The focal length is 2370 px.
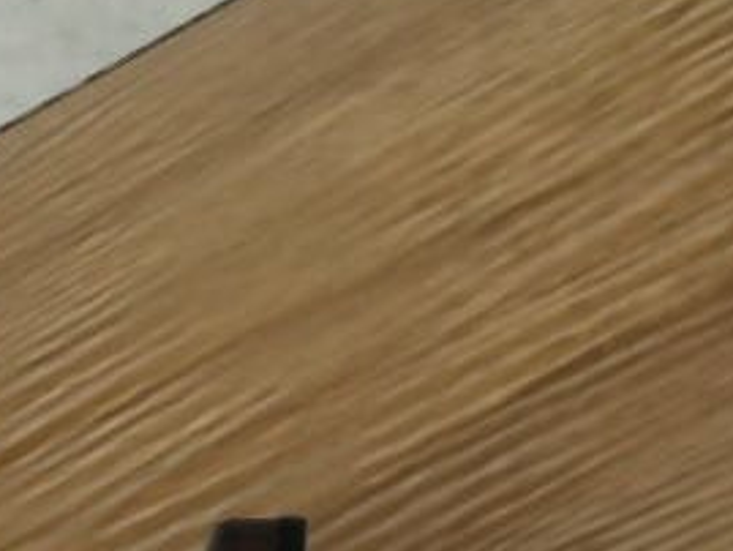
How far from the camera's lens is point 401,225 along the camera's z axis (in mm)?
524

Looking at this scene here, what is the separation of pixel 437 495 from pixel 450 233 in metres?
0.060

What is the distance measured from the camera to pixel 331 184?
0.521m

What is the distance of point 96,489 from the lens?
0.531 metres

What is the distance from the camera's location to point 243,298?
0.525m

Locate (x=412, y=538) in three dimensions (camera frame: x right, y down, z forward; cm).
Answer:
(1.1, 6.0, 53.8)

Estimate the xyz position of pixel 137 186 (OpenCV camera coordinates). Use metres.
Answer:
(-0.050, -0.019, 0.519)

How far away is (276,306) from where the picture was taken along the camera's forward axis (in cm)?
52.6

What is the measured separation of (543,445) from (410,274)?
50mm

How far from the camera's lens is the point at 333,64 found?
20.31 inches

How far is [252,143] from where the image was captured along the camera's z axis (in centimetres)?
51.8

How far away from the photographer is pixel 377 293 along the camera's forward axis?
52.6 centimetres

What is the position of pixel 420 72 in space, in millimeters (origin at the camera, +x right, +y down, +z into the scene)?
(12, -44, 517)

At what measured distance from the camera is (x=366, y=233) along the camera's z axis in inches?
20.61
